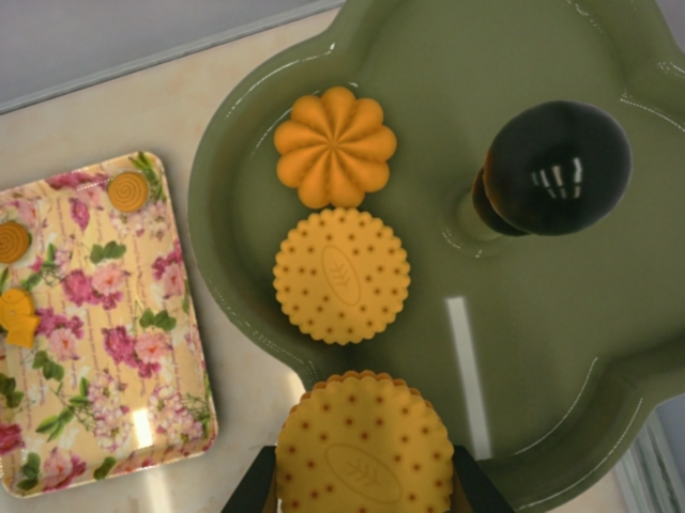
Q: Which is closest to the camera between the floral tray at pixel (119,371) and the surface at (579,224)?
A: The surface at (579,224)
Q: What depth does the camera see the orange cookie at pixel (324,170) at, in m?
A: 0.154 meters
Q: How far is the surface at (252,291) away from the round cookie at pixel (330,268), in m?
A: 0.030 meters
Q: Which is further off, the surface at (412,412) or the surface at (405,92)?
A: The surface at (405,92)
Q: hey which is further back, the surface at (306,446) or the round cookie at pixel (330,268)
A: The round cookie at pixel (330,268)
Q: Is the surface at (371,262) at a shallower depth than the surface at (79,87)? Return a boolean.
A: True
